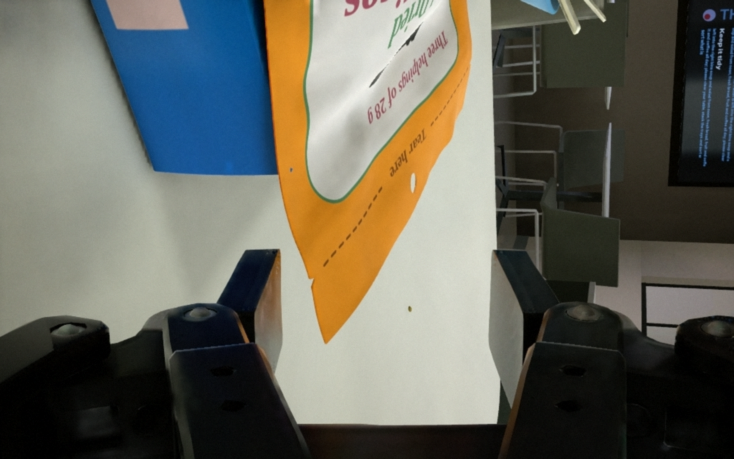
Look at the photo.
Q1. distance gripper fingertips→the orange packet at x=383, y=90? A rough figure will do.
A1. 9 centimeters

Q2. how much do we translate the arm in the plane at right angles to the fingers to target the pale utensil handle at x=567, y=3
A rough figure will do.
A2. right by 10 centimeters, up by 6 centimeters

Q3. Looking at the gripper, is point x=132, y=328 off to its left or its right?
A3. left

Q4. Point x=155, y=99 — how much sideways and how much up or down to line up? A rough figure will do.
A4. left by 5 centimeters, up by 4 centimeters

